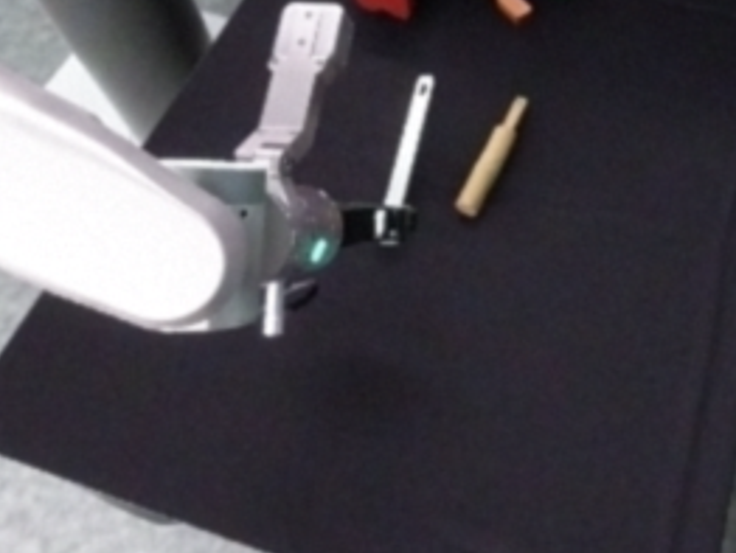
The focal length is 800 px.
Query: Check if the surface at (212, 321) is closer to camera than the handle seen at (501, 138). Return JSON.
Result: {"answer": true}
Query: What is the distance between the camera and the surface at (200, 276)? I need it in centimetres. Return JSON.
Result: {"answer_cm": 37.9}
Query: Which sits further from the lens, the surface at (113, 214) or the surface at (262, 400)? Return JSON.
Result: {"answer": "surface at (262, 400)"}
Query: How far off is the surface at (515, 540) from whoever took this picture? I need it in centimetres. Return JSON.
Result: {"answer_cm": 62.7}
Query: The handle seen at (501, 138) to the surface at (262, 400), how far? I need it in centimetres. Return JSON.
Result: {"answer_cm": 30.0}
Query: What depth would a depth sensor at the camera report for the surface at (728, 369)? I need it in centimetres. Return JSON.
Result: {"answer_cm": 63.5}
